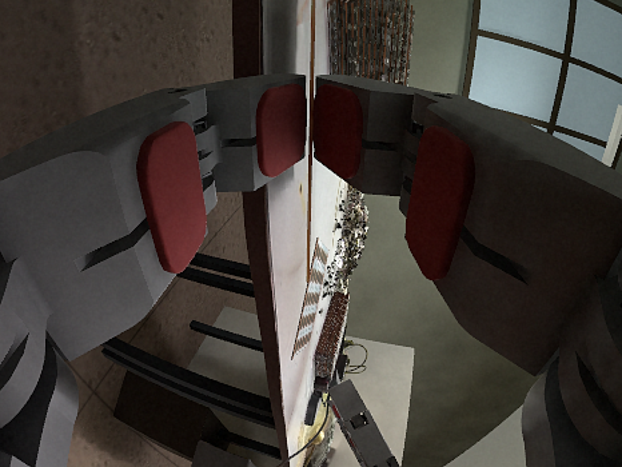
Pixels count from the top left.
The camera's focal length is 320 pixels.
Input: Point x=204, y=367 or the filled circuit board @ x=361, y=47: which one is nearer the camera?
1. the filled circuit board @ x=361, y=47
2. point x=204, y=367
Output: 1. the filled circuit board @ x=361, y=47
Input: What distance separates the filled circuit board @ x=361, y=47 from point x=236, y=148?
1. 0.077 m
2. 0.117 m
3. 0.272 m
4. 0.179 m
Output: 3. 0.272 m
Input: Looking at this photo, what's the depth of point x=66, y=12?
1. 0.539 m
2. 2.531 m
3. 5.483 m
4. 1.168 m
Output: 1. 0.539 m
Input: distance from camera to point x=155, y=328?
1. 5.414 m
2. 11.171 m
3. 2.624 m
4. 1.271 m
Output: 4. 1.271 m
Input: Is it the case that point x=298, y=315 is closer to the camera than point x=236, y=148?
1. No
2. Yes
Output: 1. No
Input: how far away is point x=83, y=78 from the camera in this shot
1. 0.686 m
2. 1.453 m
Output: 1. 0.686 m
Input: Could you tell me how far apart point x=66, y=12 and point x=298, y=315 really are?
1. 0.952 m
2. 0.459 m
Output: 1. 0.952 m
